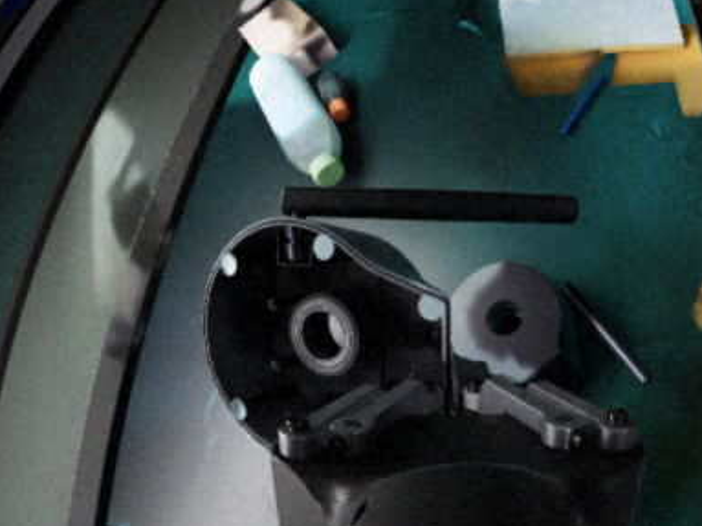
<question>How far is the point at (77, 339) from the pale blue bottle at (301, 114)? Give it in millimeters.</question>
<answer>approx. 579 mm</answer>
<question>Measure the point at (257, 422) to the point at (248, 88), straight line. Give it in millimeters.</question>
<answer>approx. 744 mm</answer>
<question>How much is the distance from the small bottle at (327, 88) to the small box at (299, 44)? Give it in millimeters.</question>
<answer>approx. 113 mm</answer>
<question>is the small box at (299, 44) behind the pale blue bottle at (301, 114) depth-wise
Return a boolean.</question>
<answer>true</answer>
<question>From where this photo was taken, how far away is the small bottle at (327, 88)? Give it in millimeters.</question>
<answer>approx. 726 mm</answer>
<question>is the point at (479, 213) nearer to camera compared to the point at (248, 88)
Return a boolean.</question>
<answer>true</answer>
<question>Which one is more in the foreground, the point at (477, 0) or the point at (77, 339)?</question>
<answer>the point at (477, 0)</answer>
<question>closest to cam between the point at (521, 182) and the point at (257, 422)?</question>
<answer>the point at (257, 422)</answer>
